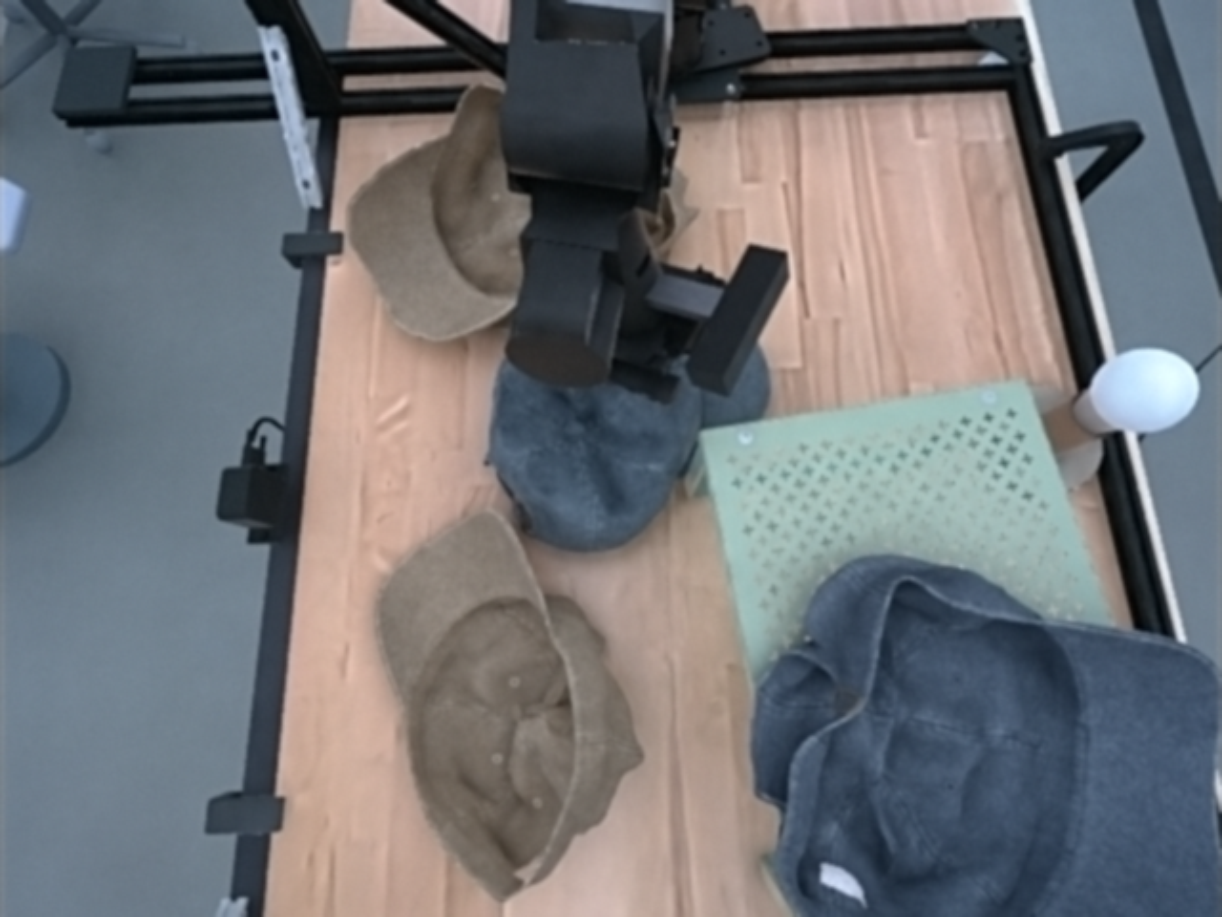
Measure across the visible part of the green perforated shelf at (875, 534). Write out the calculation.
True span ≈ 22.9 cm
Edge pixels: (725, 567), (1067, 493)
Span in pixels = √((1067 − 725)² + (567 − 493)²) = 350 px
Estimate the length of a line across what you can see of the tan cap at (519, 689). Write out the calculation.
True span ≈ 17.5 cm
Edge pixels: (408, 758), (604, 638)
Span in pixels = √((604 − 408)² + (758 − 638)²) = 230 px
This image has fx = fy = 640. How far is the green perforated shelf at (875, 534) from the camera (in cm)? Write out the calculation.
Depth = focal length × true span / span in pixels = 640 × 22.9 / 350 = 41.9 cm
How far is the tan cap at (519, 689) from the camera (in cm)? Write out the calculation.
Depth = focal length × true span / span in pixels = 640 × 17.5 / 230 = 48.7 cm
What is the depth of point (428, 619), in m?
0.542
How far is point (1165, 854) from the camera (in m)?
0.345
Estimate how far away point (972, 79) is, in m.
0.670
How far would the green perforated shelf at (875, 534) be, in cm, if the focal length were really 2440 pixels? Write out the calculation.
Depth = focal length × true span / span in pixels = 2440 × 22.9 / 350 = 159.6 cm
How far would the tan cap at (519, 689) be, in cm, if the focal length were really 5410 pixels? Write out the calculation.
Depth = focal length × true span / span in pixels = 5410 × 17.5 / 230 = 411.6 cm
